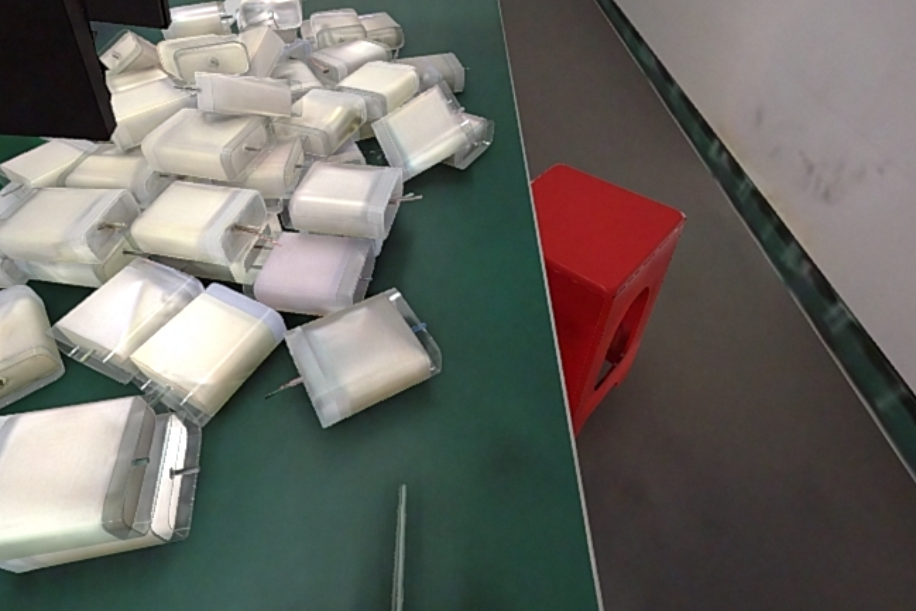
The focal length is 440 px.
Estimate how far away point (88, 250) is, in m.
0.20
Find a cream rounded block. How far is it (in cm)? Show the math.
Position in the image: (209, 329)
Edge pixels: (173, 319), (243, 382)
Size in pixels = √((243 − 173)² + (382 − 319)²) = 94 px
Actual size ≈ 4.1 cm
Distance = focal length × actual size ÷ size in pixels = 440 × 4.1 ÷ 94 = 19.2 cm
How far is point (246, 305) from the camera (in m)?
0.19
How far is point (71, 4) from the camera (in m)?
0.07
